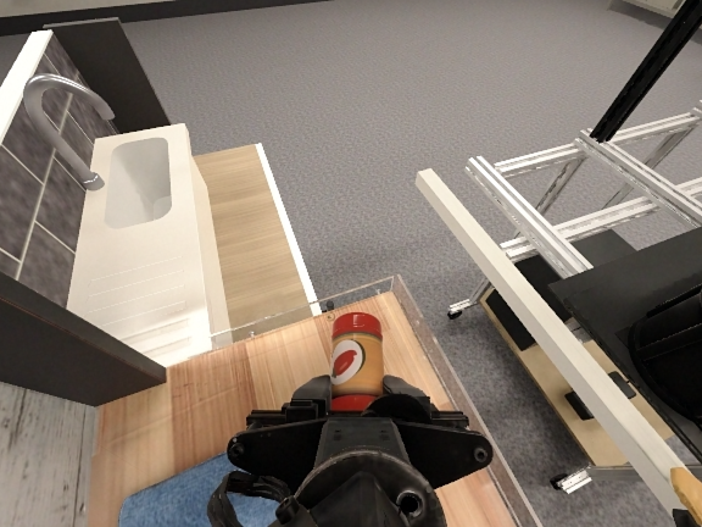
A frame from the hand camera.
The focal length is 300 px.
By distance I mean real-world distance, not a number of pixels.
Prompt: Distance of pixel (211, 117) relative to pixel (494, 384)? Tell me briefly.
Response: Roughly 1716 mm in a straight line.

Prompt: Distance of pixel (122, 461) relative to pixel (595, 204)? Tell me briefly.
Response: Roughly 1573 mm in a straight line.

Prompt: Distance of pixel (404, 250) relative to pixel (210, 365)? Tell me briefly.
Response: Roughly 889 mm in a straight line.

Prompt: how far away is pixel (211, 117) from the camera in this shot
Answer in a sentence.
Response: I'd estimate 1554 mm.

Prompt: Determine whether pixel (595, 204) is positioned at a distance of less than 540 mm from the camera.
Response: No.

